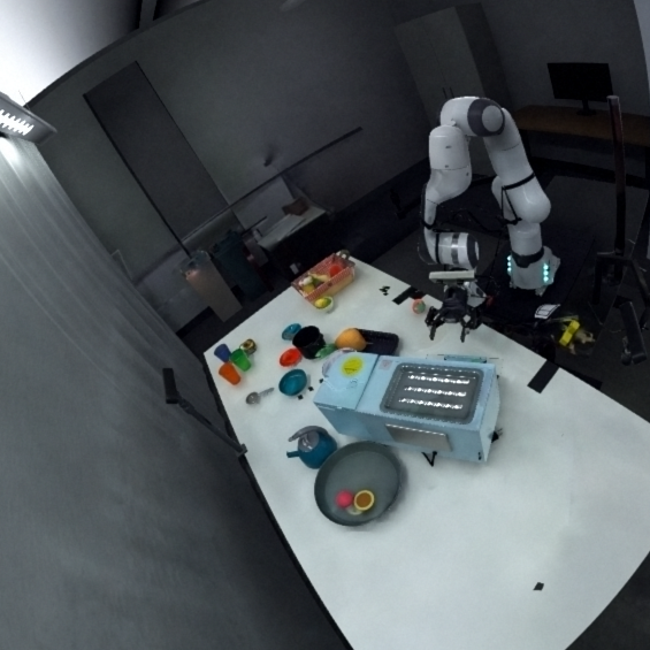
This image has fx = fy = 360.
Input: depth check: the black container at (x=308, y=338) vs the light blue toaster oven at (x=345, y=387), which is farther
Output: Between the black container at (x=308, y=338) and the light blue toaster oven at (x=345, y=387), the one lying at greater depth is the black container.
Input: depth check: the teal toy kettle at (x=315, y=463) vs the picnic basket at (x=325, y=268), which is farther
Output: Between the teal toy kettle at (x=315, y=463) and the picnic basket at (x=325, y=268), the one lying at greater depth is the picnic basket.
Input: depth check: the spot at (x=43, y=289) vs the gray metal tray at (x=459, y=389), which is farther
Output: Between the spot at (x=43, y=289) and the gray metal tray at (x=459, y=389), the one lying at greater depth is the spot at (x=43, y=289).
